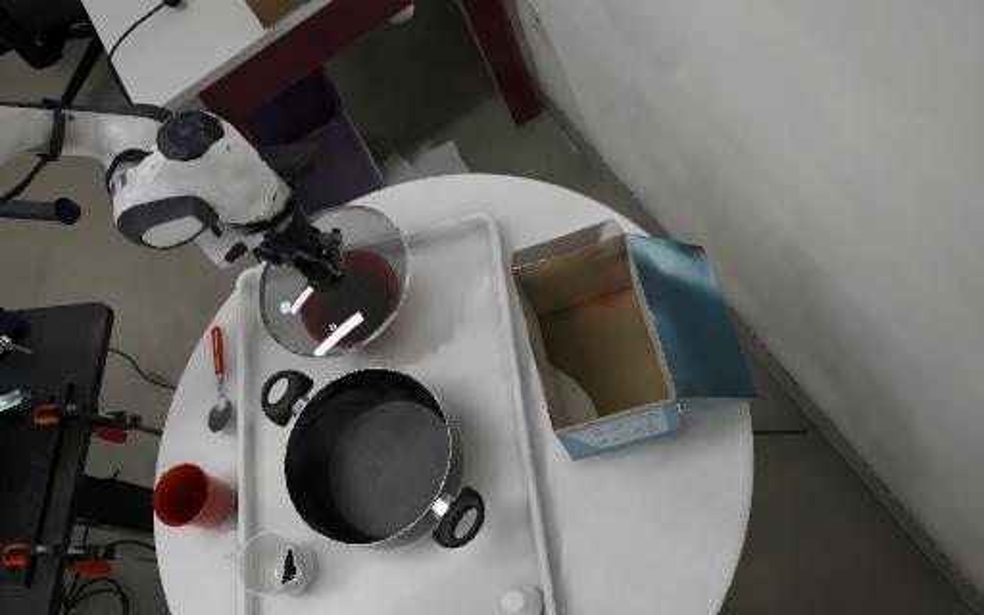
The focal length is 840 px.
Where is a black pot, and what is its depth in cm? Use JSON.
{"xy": [375, 435], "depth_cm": 125.8}
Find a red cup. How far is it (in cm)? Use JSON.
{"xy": [193, 491], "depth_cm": 130.0}
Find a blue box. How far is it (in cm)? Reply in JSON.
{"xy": [633, 398], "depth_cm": 118.8}
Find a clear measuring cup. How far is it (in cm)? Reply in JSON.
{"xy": [270, 552], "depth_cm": 120.5}
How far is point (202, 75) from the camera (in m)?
1.646
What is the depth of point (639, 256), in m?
1.097
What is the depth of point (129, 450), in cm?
224.3
